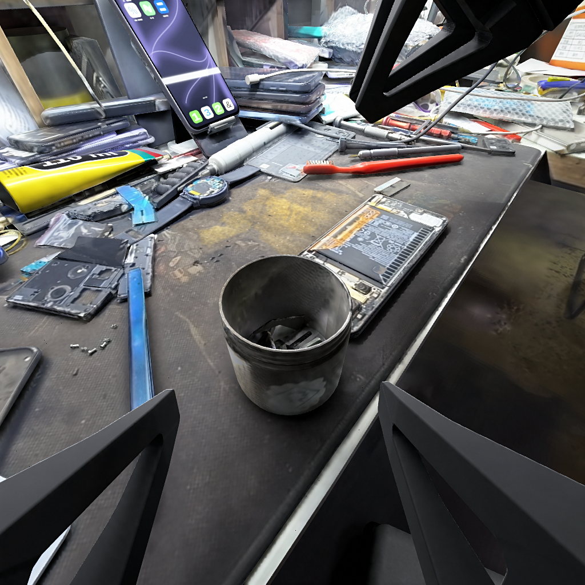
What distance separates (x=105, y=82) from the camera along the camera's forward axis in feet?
1.265

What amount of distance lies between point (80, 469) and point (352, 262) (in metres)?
0.191

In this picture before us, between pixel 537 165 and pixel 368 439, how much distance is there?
0.912 meters

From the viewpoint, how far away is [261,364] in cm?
12.0

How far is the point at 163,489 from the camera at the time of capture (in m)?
0.133

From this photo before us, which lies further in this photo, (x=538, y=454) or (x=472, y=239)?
(x=538, y=454)

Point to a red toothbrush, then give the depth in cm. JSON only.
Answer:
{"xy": [407, 164], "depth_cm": 33.4}

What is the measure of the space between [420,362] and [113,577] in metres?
1.295

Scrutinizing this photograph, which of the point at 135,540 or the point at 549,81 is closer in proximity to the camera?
the point at 135,540

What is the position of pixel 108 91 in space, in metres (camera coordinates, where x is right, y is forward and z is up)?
(-0.238, 0.392, 0.259)

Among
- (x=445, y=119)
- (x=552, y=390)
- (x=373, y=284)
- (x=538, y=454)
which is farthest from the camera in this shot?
(x=552, y=390)

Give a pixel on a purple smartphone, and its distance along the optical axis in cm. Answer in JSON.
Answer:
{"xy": [162, 32], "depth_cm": 30.7}

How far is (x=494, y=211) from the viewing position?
0.935 feet

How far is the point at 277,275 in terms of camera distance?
6.25 inches

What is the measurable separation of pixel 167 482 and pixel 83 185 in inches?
10.79

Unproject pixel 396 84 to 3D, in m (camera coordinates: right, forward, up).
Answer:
(0.063, 0.182, 0.125)

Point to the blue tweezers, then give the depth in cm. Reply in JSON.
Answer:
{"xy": [140, 378], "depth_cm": 15.6}

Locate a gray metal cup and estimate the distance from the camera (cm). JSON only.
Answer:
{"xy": [274, 287], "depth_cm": 16.5}

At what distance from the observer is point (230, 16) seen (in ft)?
1.854

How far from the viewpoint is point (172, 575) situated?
114 millimetres

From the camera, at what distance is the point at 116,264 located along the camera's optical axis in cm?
22.6
